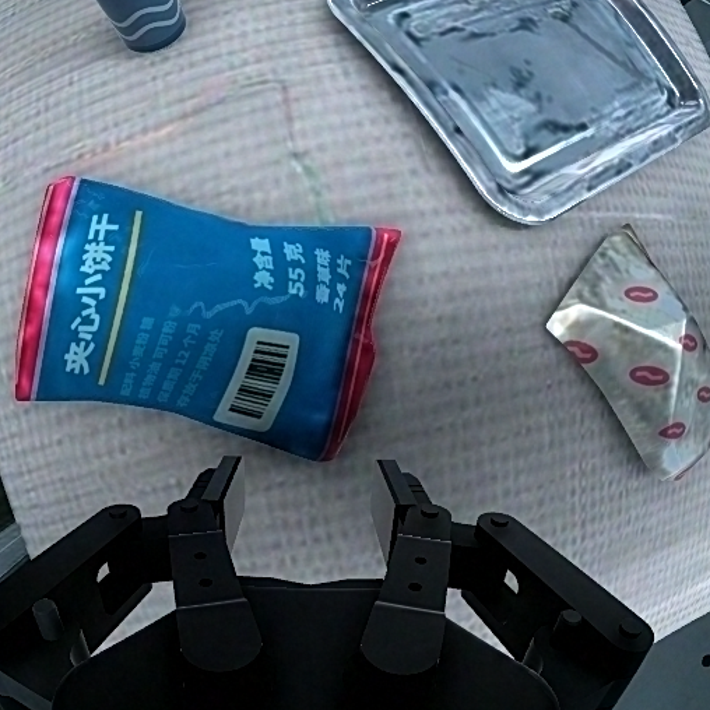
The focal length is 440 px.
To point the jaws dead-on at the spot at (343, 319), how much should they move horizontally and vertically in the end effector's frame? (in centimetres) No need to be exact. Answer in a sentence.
The alignment correction needed for the spot at (343, 319) in the gripper's frame is 2 cm right and 5 cm up.
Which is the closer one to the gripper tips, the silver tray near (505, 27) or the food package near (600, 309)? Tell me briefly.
The food package.
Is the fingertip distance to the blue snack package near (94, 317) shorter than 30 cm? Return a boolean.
True
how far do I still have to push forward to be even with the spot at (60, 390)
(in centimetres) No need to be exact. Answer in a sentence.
It's 6 cm.
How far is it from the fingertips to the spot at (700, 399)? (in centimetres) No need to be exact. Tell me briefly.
24 cm away.
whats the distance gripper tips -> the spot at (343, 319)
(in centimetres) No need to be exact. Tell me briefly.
Looks like 8 cm.
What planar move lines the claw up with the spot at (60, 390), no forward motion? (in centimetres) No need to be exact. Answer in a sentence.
Move 13 cm left and 2 cm up to align with the spot at (60, 390).
